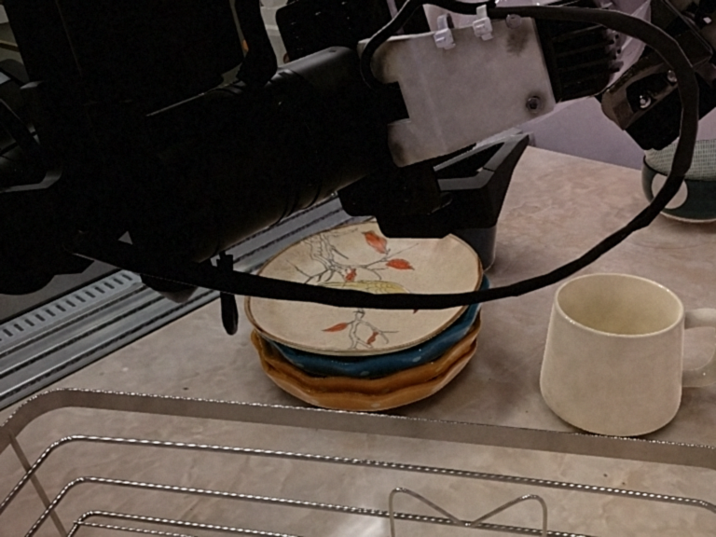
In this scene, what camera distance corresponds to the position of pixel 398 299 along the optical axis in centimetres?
29.2

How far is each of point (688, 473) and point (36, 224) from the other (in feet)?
1.465

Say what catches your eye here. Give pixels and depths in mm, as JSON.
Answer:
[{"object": "orange dotted plate", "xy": [398, 393], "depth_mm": 576}, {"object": "metal wire dish rack", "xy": [38, 408], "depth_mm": 452}, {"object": "cream mug", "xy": [597, 383], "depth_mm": 533}]

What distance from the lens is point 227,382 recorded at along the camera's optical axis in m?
0.640

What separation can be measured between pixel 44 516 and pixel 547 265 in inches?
20.68

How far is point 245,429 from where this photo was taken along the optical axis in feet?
1.925

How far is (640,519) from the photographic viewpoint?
1.589 ft

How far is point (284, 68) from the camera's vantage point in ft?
0.989

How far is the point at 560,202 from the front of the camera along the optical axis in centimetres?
90.8

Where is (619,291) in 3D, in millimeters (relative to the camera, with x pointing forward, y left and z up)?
(592, -204, -18)

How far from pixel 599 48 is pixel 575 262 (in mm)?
85

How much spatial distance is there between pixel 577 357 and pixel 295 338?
213 millimetres

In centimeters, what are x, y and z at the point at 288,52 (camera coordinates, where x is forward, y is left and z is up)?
(35.0, 3.2, 10.0)

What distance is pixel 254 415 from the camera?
1.420 ft

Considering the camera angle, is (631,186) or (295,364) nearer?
(295,364)

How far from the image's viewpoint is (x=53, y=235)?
27.2 cm

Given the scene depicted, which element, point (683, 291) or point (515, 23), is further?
point (683, 291)

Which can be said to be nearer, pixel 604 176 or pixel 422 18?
pixel 422 18
